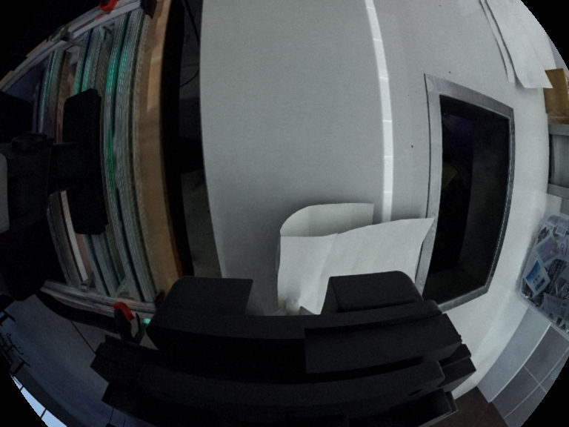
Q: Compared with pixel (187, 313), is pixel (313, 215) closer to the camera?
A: nope
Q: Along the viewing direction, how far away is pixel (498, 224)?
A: 21.1 centimetres
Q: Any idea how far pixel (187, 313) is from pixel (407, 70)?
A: 23.1 centimetres
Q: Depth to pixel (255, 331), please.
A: 3.3 centimetres
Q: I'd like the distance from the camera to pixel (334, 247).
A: 15.1 centimetres
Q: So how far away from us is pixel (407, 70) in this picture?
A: 15.0 centimetres
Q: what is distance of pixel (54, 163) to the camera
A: 14.0 centimetres
